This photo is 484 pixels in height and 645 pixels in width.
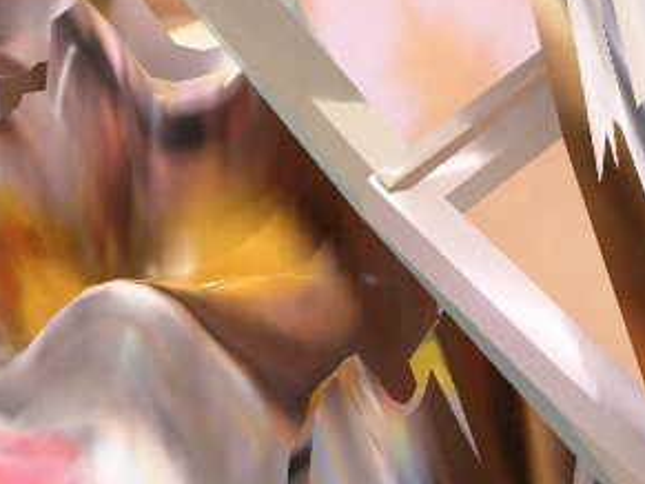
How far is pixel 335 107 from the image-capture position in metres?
0.308

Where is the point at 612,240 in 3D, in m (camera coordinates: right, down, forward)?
(0.013, 0.000, 0.286)

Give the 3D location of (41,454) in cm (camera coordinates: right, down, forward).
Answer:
(-2.4, 1.8, 56.0)

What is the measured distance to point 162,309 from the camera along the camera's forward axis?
0.566m

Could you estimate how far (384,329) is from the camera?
0.590m

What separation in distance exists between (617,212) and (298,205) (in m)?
0.313

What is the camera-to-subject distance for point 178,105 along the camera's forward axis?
1.989 ft

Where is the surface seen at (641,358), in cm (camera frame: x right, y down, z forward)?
(1.4, 0.5, 28.3)

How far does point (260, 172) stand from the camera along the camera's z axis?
602 millimetres

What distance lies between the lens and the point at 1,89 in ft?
1.964

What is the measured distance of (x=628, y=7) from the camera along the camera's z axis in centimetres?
23.1

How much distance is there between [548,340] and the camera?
295 mm

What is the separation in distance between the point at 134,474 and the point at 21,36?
65mm

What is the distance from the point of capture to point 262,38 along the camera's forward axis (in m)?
0.312
